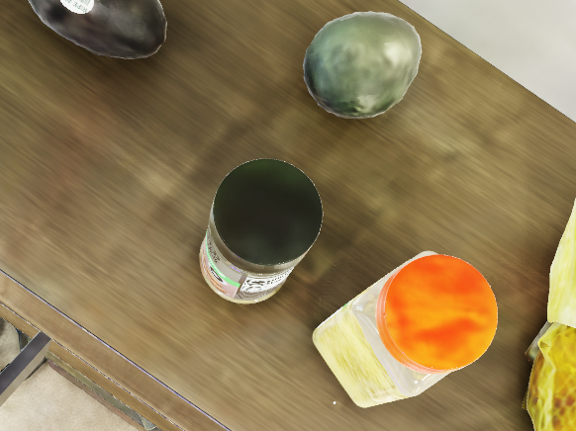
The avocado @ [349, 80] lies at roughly 553 millimetres from the camera.
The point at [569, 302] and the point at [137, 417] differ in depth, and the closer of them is the point at [569, 302].
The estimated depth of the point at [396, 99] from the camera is 574 millimetres.
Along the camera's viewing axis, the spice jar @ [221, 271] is 512 millimetres out.
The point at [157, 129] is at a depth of 588 millimetres.
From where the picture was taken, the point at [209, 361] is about 557 millimetres away.
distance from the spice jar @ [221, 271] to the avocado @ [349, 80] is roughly 138 millimetres
